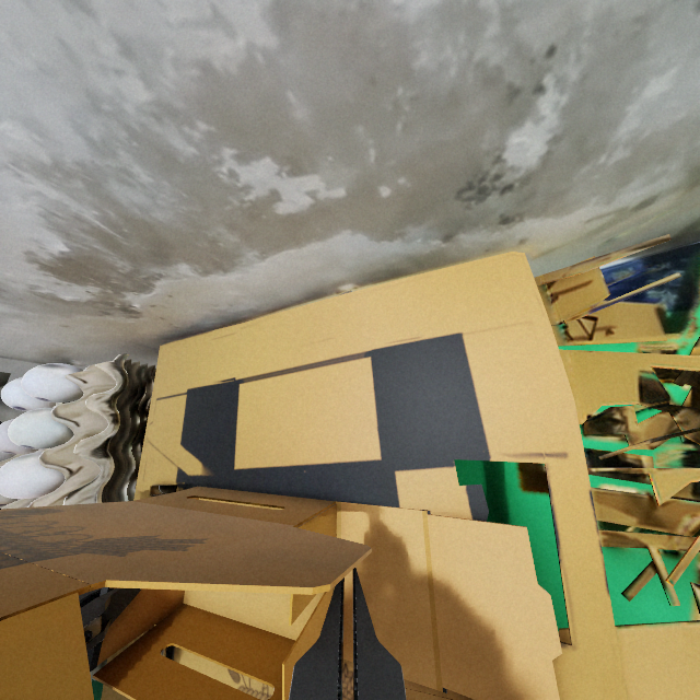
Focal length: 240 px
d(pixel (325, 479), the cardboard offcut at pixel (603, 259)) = 0.34 m
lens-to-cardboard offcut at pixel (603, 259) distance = 0.24 m
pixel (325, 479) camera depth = 0.19 m
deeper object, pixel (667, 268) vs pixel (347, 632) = pixel (667, 268)
